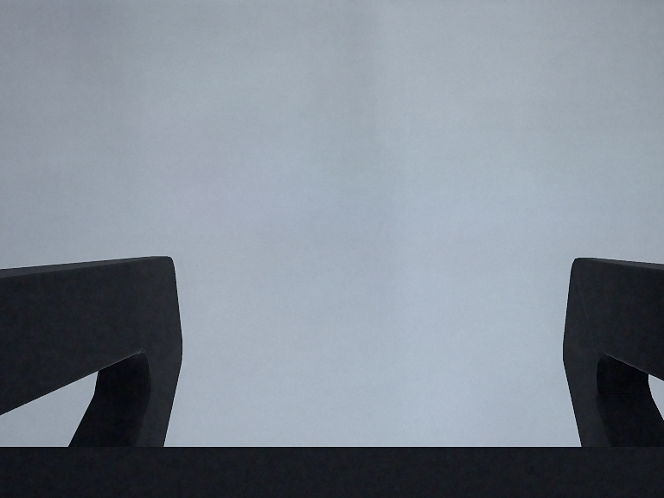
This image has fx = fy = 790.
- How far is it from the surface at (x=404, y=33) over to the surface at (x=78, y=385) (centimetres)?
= 12
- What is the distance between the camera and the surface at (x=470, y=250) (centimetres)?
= 19
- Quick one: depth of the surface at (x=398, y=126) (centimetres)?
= 18
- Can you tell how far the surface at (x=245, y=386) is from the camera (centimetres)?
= 21
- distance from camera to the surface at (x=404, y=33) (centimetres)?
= 17
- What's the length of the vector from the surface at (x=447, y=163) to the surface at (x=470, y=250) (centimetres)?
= 2
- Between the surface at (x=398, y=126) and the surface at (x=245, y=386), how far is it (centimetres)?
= 8
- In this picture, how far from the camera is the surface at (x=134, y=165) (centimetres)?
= 18
